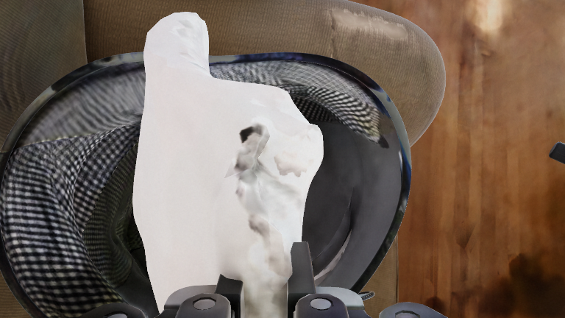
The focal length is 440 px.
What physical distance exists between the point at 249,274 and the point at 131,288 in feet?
1.88

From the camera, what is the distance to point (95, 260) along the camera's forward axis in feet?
1.89

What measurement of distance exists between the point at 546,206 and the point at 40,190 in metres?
1.69

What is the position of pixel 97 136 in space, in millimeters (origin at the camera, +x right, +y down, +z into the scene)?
(-193, -23, 463)

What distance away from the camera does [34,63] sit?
552mm

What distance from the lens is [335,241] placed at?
20.16 inches

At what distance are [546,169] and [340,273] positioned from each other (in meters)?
1.53

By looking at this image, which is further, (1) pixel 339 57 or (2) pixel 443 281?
(2) pixel 443 281

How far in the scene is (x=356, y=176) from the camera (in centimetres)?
56.0

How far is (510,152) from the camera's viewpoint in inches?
65.01

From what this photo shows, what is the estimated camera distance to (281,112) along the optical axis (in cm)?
15.6

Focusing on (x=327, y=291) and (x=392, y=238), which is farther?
(x=392, y=238)

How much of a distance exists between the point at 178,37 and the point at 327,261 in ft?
1.18

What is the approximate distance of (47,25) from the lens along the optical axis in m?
0.57

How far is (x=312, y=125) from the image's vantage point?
15.4cm

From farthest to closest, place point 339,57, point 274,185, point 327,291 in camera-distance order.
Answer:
1. point 339,57
2. point 274,185
3. point 327,291

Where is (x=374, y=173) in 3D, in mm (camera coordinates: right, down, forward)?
(106, 16, 508)
